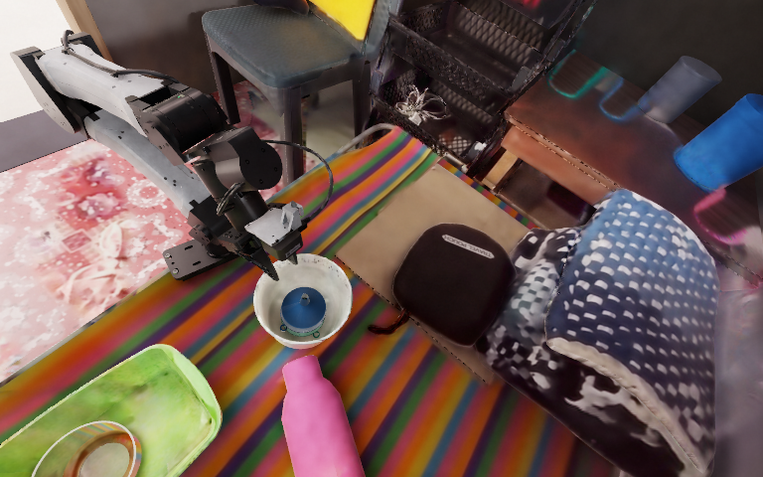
Q: Can I get the width of the grey cylindrical container at <665, 106> (millimeters)?
A: 113
Q: Quick check: the blue funnel at <296, 321> wider than 200 millimeters?
A: Nope
Q: For this image, determine the depth of the blue funnel at <296, 321>. (Unit: millimeters)
A: 567
